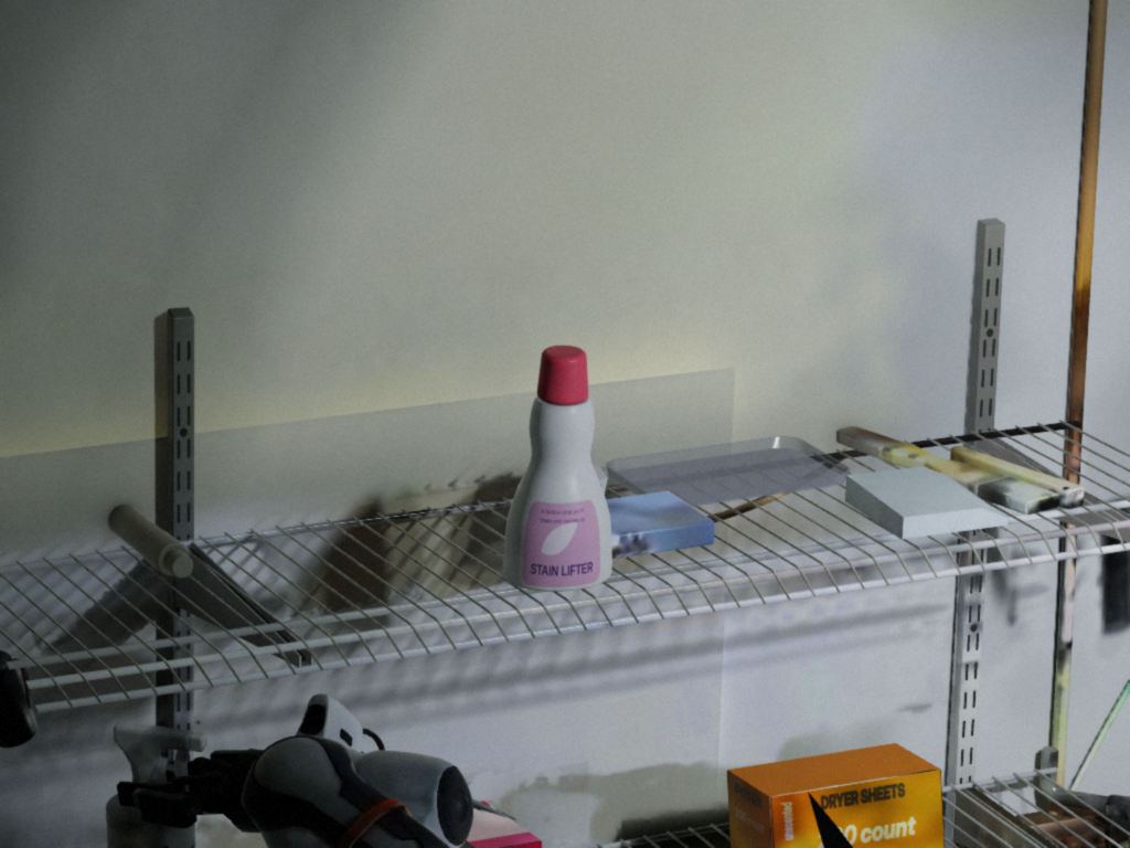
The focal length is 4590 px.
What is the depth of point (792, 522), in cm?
460.8
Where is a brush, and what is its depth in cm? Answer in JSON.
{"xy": [1008, 469], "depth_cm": 443.6}
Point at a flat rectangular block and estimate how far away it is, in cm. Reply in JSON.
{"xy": [942, 501], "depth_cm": 433.1}
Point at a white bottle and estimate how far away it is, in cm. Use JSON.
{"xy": [564, 549], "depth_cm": 413.3}
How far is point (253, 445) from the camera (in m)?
4.315
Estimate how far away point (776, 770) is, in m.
4.447
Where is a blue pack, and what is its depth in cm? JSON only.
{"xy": [652, 529], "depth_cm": 424.2}
